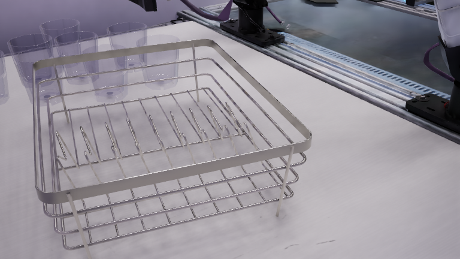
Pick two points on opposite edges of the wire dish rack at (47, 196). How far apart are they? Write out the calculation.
Physical span ≈ 33.0 cm
Edge pixels: (34, 163), (305, 126)
Apparent span = √((305 − 34)² + (163 − 126)²) = 274 px
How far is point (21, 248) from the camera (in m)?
0.58
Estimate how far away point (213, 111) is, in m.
0.89
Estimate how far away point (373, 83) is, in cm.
98.4
